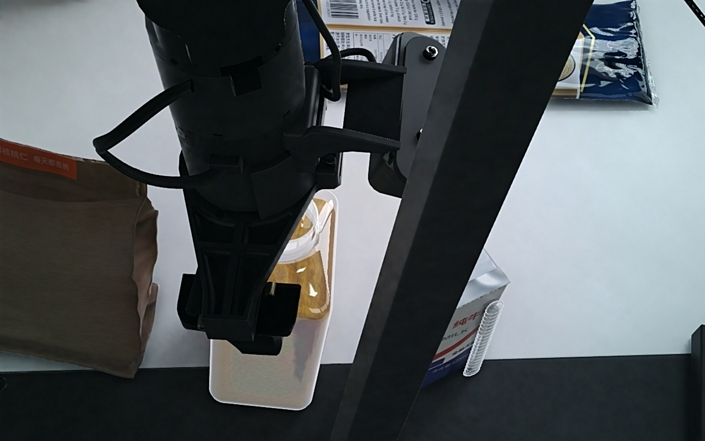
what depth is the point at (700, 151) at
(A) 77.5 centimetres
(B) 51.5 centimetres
(A)

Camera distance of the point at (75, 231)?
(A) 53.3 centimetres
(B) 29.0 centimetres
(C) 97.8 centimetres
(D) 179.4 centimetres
(A)

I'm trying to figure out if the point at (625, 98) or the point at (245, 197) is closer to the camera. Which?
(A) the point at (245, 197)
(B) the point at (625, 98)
(A)

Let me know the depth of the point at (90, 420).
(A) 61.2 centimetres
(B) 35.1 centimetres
(A)

